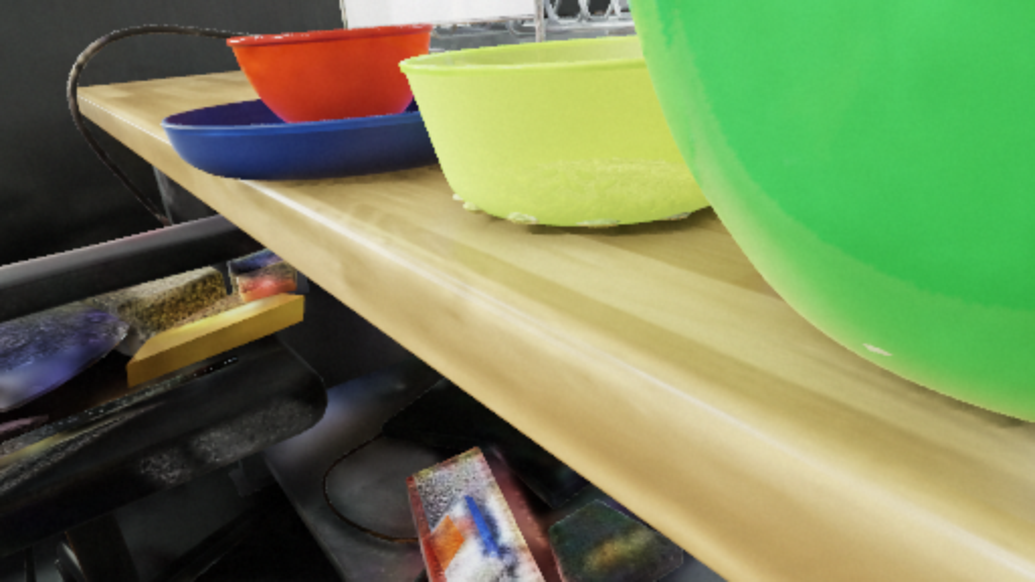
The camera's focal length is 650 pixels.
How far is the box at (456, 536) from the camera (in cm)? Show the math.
Actual size: about 12.4 cm
Opposite edges: (422, 551), (511, 513)
Size in pixels = sqrt((511 - 422)^2 + (551 - 513)^2) = 97 px
Distance from the camera = focal length * actual size / size in pixels = 650 * 12.4 / 97 = 83.1 cm
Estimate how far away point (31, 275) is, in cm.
48.5
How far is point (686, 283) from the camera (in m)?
0.147
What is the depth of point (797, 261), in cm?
8.9
